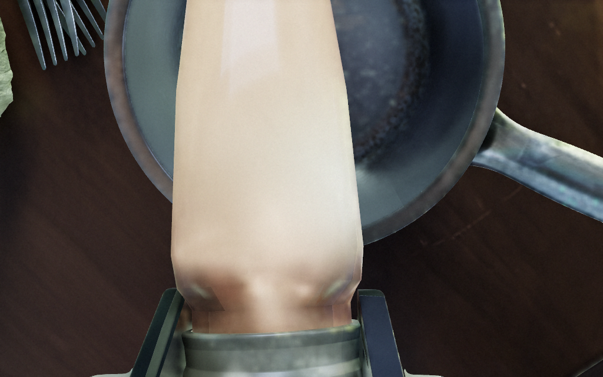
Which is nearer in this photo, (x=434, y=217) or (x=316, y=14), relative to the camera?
(x=316, y=14)

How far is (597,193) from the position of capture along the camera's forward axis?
0.211 meters

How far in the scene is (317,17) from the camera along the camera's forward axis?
4.77 inches

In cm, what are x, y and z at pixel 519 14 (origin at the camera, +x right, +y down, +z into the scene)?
(11.2, -9.0, 27.5)

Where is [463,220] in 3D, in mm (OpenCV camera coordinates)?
(94, 19, 309)

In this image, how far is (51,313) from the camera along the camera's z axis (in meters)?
0.332

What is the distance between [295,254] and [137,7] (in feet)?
0.481

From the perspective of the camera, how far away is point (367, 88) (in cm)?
28.4

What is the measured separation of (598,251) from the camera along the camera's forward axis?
0.314 metres

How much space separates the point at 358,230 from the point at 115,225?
23.5 centimetres

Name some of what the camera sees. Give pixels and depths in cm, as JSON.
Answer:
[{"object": "fork", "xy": [99, 32], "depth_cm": 26.3}, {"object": "metal cutlery", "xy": [22, 3], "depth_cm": 26.7}]

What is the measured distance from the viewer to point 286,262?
108mm

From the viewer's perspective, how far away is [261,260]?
0.353 ft

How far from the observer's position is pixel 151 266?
32.1 cm

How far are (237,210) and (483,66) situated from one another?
0.469ft

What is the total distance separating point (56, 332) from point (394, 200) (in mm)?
237

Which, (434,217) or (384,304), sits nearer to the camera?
(384,304)

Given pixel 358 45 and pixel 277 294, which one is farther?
pixel 358 45
